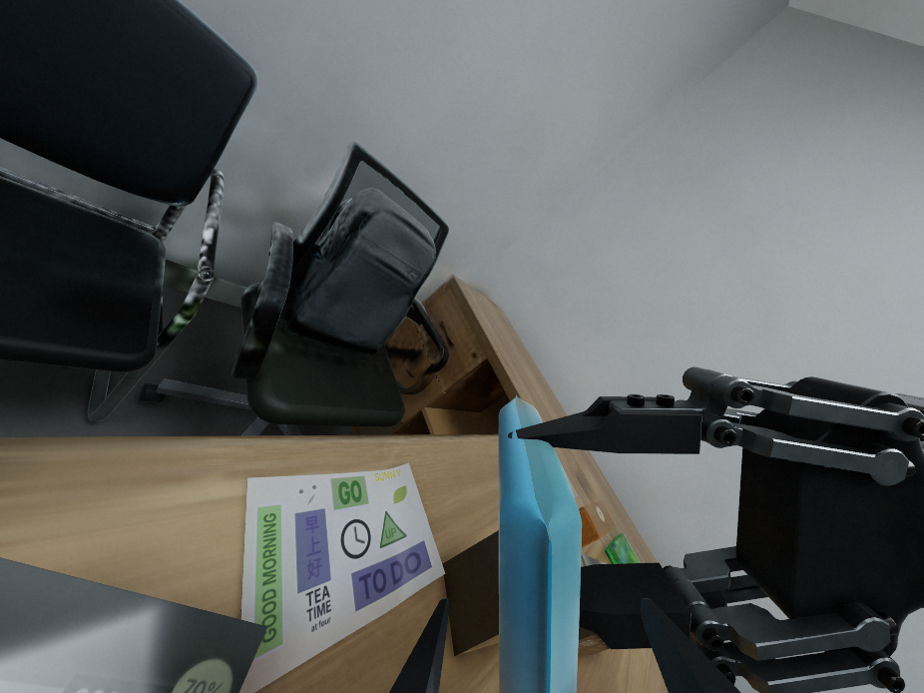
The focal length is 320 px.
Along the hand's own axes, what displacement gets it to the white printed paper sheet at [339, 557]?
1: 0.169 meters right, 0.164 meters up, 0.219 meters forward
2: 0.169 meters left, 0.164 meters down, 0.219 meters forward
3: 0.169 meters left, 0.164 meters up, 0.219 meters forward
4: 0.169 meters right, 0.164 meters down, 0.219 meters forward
2

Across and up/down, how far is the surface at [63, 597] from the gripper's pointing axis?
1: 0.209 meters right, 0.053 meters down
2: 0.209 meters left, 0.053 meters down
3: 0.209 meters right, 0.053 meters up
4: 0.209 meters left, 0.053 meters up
2

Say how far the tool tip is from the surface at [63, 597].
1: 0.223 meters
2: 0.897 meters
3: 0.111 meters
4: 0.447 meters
1

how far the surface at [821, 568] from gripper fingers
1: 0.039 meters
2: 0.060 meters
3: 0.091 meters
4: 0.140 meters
3

